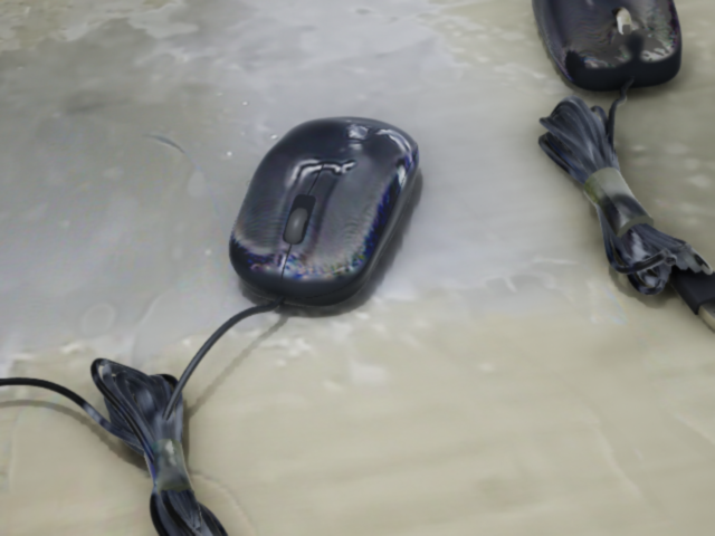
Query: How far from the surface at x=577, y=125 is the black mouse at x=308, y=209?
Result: 128 millimetres
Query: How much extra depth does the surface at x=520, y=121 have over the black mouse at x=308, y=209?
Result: 81 millimetres
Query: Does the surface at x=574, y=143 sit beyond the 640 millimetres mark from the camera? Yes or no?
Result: no
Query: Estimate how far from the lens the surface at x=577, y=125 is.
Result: 434 millimetres
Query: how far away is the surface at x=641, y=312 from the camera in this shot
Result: 374 millimetres
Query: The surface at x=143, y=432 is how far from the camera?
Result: 328 millimetres
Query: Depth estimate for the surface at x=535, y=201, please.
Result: 423 millimetres
